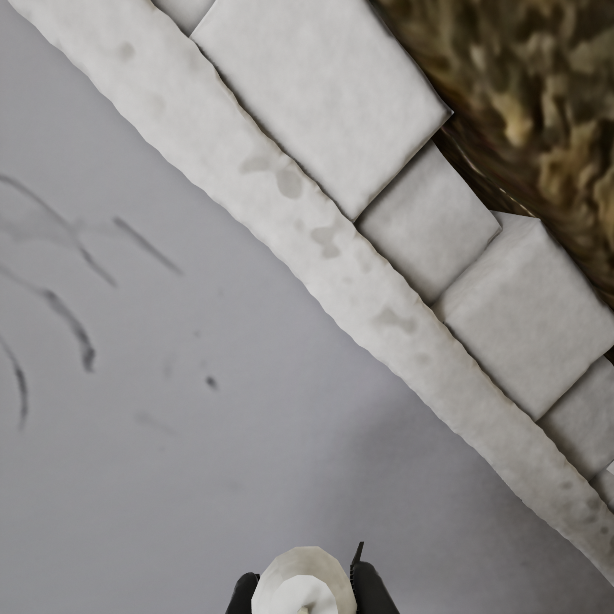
the point at (425,18) further from lens than the point at (405,565)
Yes or no?
Answer: No
Which is the more faraway one, the point at (135,290) or the point at (578,102)?
Answer: The point at (135,290)
Estimate the distance between the camera and the point at (10,78).
Answer: 14.6 centimetres
